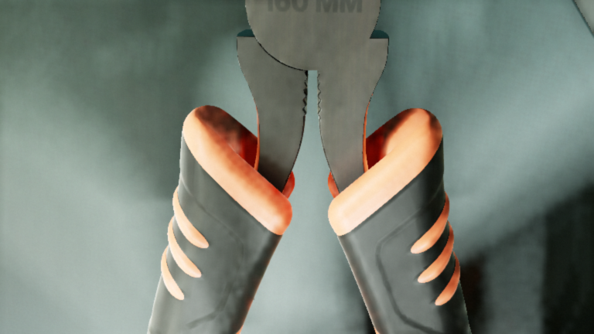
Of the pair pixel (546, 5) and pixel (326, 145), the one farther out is pixel (546, 5).
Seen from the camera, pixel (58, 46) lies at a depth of 4.3 inches.
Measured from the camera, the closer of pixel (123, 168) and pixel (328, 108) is pixel (328, 108).
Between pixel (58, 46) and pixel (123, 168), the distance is 1.1 inches.
